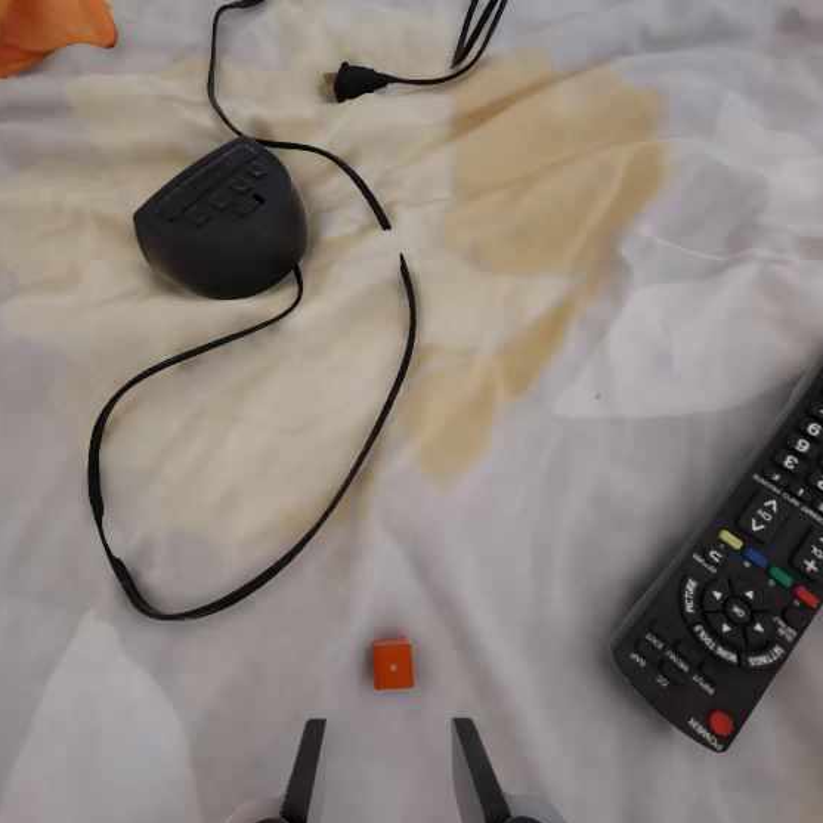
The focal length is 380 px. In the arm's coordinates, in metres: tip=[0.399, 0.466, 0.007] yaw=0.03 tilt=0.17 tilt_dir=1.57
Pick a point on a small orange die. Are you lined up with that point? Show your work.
Small orange die: pixel (389, 658)
Going straight down, the gripper lands at: (385, 691)
Offset right in the image ≈ 0.002 m
Offset up in the image ≈ 0.017 m
Image right, in the arm's axes = (cos(yaw), sin(yaw)) = (cos(0.03), sin(0.03)) = (1.000, 0.030)
Image up, in the arm's axes = (-sin(yaw), cos(yaw)) = (-0.030, 1.000)
Move = offset right × image right + offset up × image up = 0.002 × (1.000, 0.030) + 0.017 × (-0.030, 1.000) = (0.001, 0.017) m
New position = tip + move = (0.399, 0.466) + (0.001, 0.017) = (0.400, 0.483) m
Distance to move = √(0.001² + 0.017²) = 0.017 m
Lined up (within 0.02 m)? 0.017 < 0.02, so yes
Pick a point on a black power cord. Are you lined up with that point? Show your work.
Black power cord: pixel (133, 590)
Going straight down, the gripper lands at: (385, 691)
Offset right in the image ≈ -0.114 m
Offset up in the image ≈ 0.041 m
Image right, in the arm's axes = (cos(yaw), sin(yaw)) = (cos(0.03), sin(0.03)) = (1.000, 0.030)
Image up, in the arm's axes = (-sin(yaw), cos(yaw)) = (-0.030, 1.000)
Move = offset right × image right + offset up × image up = -0.114 × (1.000, 0.030) + 0.041 × (-0.030, 1.000) = (-0.115, 0.038) m
New position = tip + move = (0.399, 0.466) + (-0.115, 0.038) = (0.284, 0.504) m
Distance to move = √((-0.115)² + 0.038²) = 0.121 m
Lined up (within 0.02 m)? 0.121 ≥ 0.02, so no
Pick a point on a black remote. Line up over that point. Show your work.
Black remote: pixel (792, 517)
Going straight down, the gripper lands at: (385, 691)
Offset right in the image ≈ 0.173 m
Offset up in the image ≈ 0.072 m
Image right, in the arm's axes = (cos(yaw), sin(yaw)) = (cos(0.03), sin(0.03)) = (1.000, 0.030)
Image up, in the arm's axes = (-sin(yaw), cos(yaw)) = (-0.030, 1.000)
Move = offset right × image right + offset up × image up = 0.173 × (1.000, 0.030) + 0.072 × (-0.030, 1.000) = (0.171, 0.077) m
New position = tip + move = (0.399, 0.466) + (0.171, 0.077) = (0.570, 0.543) m
Distance to move = √(0.171² + 0.077²) = 0.188 m
Lined up to begin with (within 0.02 m)? 0.188 ≥ 0.02, so no
